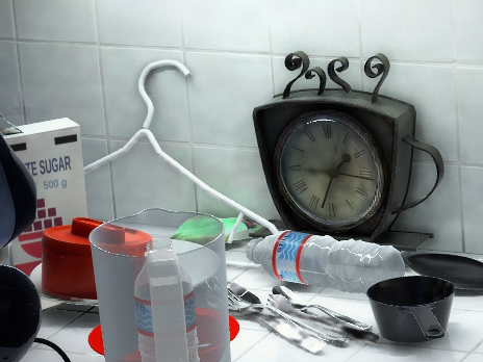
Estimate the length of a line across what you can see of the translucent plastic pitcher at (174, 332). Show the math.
Actual span ~ 11.7 cm
Opposite edges: (102, 336), (228, 330)
Apparent span = sqrt((228 - 102)**2 + (336 - 330)**2) = 126 px
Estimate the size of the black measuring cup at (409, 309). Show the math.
Actual span ~ 8.1 cm
Opposite edges: (371, 309), (450, 309)
Apparent span = 450 - 371 = 79 px
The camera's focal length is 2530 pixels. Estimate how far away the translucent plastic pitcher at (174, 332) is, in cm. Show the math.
Distance from the camera = focal length * actual span / apparent span = 2530 * 11.7 / 126 = 234.9 cm
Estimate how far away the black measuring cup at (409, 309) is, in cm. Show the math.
Distance from the camera = focal length * actual span / apparent span = 2530 * 8.1 / 79 = 259.4 cm
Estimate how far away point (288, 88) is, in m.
2.82
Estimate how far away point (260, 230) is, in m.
2.88
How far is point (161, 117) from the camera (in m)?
2.93
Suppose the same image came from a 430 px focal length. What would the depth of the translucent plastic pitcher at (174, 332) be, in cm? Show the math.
Distance from the camera = focal length * actual span / apparent span = 430 * 11.7 / 126 = 39.9 cm
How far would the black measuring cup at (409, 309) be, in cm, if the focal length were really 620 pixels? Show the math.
Distance from the camera = focal length * actual span / apparent span = 620 * 8.1 / 79 = 63.6 cm
